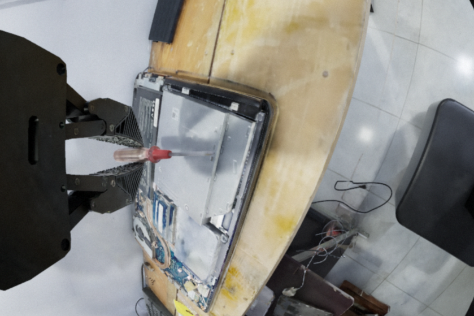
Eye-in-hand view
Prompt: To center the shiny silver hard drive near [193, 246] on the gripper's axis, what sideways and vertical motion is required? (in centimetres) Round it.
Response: 4 centimetres right; 12 centimetres down

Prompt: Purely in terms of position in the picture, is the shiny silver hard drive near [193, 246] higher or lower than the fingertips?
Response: lower

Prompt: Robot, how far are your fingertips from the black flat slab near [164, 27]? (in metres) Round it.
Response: about 0.18 metres

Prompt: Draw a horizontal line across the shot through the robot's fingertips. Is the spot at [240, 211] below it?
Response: yes

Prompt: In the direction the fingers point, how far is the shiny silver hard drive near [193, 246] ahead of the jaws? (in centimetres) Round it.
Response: about 6 centimetres

